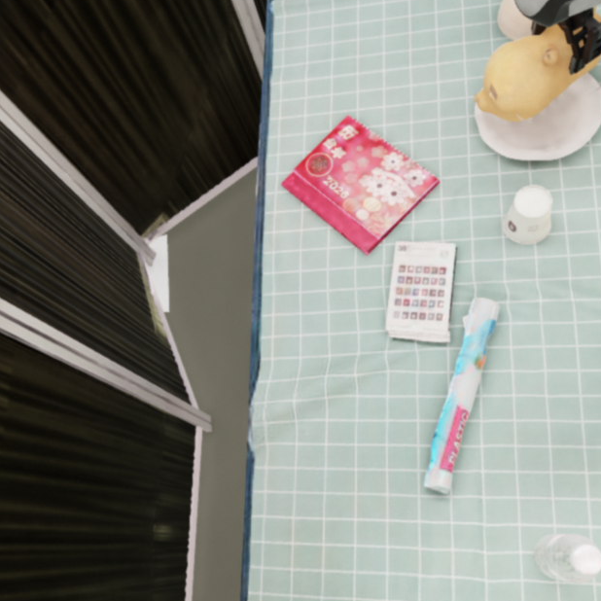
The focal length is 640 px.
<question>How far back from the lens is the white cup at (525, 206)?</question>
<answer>about 100.2 cm</answer>
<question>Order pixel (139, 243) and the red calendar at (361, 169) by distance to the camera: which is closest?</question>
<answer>the red calendar at (361, 169)</answer>
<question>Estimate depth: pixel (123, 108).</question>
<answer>about 160.0 cm</answer>
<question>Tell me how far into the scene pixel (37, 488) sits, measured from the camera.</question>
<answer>about 103.9 cm</answer>
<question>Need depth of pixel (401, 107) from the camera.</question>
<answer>about 119.5 cm</answer>
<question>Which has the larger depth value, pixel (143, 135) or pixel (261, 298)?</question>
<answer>pixel (143, 135)</answer>
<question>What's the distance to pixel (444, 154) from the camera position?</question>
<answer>about 114.3 cm</answer>
